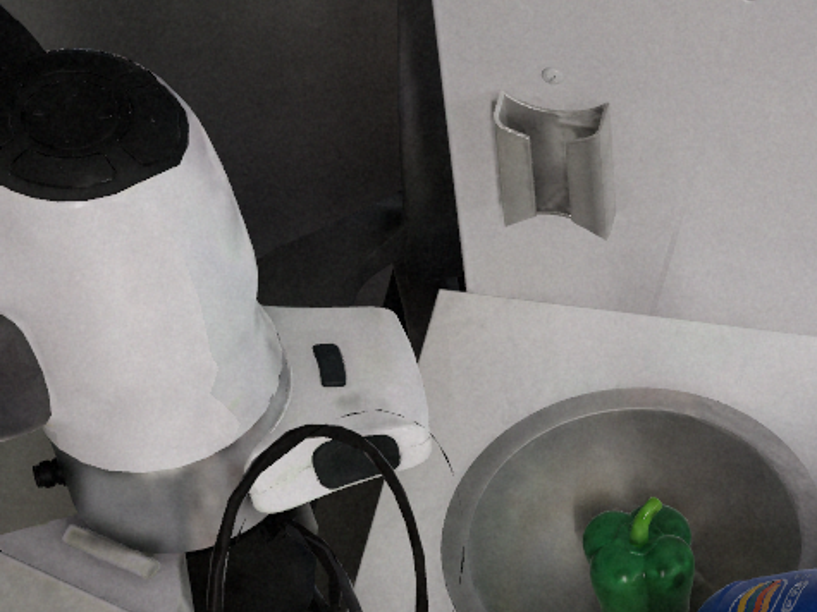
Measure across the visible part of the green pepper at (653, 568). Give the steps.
True size: about 4.5 cm
Edges: (591, 584), (694, 559)
Apparent size = sqrt((694 - 591)^2 + (584 - 559)^2) = 106 px
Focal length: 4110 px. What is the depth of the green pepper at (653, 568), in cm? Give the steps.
Depth = focal length * true size / apparent size = 4110 * 4.5 / 106 = 174.5 cm
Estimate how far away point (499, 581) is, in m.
1.774
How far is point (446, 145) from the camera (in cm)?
213.6
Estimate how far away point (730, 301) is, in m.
1.799
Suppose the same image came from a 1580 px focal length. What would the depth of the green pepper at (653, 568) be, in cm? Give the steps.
Depth = focal length * true size / apparent size = 1580 * 4.5 / 106 = 67.1 cm
